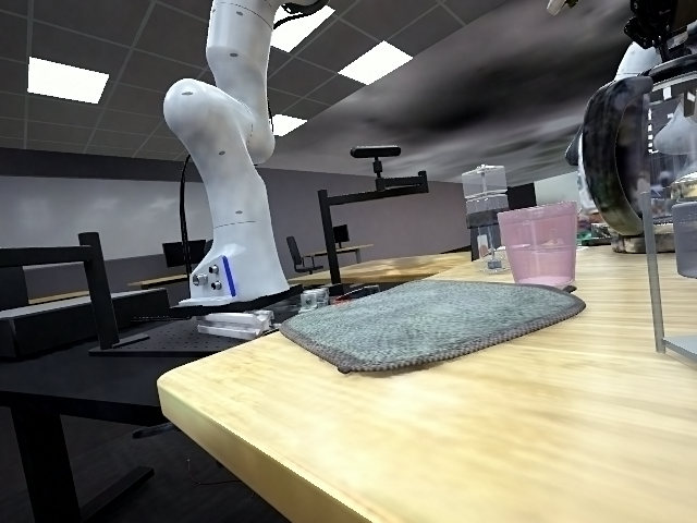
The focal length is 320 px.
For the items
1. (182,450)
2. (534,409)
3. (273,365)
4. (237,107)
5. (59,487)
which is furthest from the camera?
(182,450)

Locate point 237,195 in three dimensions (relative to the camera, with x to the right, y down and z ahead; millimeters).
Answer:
(-202, -120, 581)

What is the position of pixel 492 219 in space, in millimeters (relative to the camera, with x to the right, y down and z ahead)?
(203, -59, 447)

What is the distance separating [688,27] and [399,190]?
922 millimetres

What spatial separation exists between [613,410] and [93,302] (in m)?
0.766

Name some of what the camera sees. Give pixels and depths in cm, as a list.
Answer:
- pink cup (533, 247): 31.9 cm
- gray cloth mat (417, 326): 24.6 cm

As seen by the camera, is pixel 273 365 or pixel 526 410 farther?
pixel 273 365

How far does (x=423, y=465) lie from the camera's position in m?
0.103

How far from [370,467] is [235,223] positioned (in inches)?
21.24

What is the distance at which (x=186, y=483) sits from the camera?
1.223 meters

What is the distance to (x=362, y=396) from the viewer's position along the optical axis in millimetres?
156

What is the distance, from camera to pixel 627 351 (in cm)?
16.0

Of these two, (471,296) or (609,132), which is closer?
(471,296)

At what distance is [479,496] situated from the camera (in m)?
0.088

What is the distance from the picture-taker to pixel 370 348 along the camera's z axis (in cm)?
21.2

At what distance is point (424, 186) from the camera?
108.4 cm

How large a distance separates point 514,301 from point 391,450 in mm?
209

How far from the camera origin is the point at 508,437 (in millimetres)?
111
